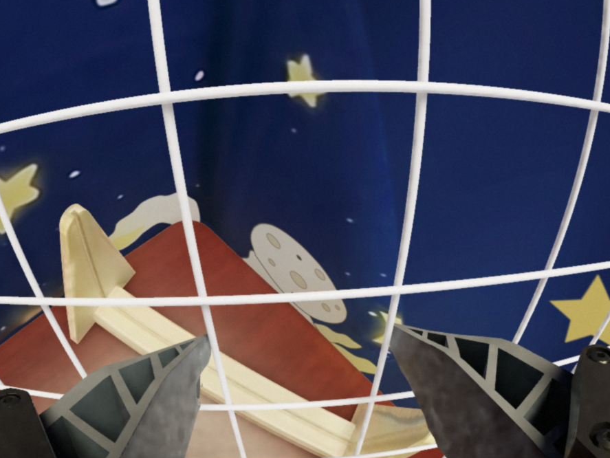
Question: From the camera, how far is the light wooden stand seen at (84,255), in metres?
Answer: 0.322 metres

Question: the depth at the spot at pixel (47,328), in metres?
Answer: 0.386 metres

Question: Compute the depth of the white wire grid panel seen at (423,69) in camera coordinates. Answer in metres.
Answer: 0.067 metres

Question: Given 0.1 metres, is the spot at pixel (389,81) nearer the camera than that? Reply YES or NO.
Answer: YES

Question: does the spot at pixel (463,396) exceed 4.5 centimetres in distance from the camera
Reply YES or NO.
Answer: YES

